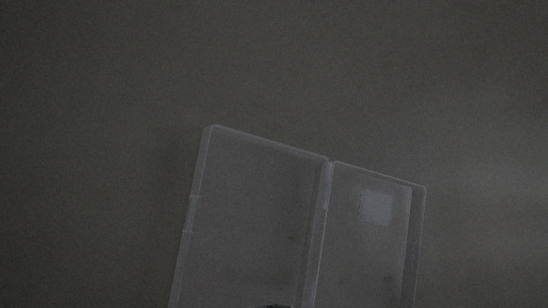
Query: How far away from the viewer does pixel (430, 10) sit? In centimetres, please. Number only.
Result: 40.4
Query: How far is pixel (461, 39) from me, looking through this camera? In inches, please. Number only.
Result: 16.6
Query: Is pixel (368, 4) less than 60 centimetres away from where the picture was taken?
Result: Yes
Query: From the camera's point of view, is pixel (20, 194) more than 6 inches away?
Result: Yes
